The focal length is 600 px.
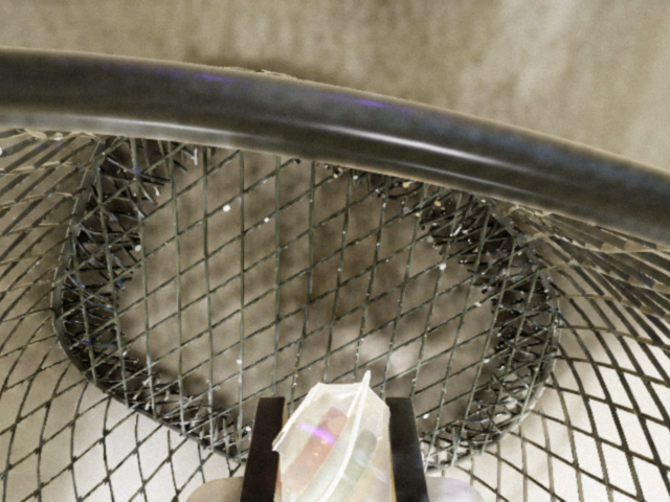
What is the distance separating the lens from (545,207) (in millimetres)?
24

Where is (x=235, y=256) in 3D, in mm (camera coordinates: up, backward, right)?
(-1, -151, -25)

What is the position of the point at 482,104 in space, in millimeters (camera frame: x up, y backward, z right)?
(32, -131, 32)

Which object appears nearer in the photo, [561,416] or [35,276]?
[35,276]

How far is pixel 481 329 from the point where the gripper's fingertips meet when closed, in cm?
4.7

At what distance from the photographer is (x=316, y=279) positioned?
15.5cm

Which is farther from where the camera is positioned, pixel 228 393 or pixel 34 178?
pixel 228 393

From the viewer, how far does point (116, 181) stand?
0.141m

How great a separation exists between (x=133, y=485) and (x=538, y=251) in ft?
0.484

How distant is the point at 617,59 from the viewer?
126 millimetres

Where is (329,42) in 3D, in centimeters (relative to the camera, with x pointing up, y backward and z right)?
(4.3, -12.4, -0.1)

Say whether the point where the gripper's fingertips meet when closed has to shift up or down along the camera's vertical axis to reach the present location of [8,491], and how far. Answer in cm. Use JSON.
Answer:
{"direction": "down", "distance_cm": 3.2}

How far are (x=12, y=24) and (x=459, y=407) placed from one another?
0.488 feet

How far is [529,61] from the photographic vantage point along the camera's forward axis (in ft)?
0.413

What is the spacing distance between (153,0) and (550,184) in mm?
118

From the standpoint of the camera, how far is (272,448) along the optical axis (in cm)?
13.5

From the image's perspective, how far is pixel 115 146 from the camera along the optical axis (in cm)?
13.2

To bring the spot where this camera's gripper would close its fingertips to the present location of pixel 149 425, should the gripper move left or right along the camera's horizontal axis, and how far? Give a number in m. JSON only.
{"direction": "left", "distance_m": 0.056}

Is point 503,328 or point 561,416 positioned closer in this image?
point 503,328

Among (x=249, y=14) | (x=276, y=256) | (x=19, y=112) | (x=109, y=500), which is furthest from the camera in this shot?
(x=109, y=500)

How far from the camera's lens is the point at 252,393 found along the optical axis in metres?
0.175

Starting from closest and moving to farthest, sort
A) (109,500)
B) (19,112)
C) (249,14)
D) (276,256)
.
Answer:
(19,112) → (249,14) → (276,256) → (109,500)

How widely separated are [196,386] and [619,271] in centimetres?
12.2

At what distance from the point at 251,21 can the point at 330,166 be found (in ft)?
0.114

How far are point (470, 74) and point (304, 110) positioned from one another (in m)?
0.115

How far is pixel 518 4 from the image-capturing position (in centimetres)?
12.0

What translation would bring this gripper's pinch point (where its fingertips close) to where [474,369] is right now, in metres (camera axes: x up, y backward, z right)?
(0.013, -0.011, 0.040)
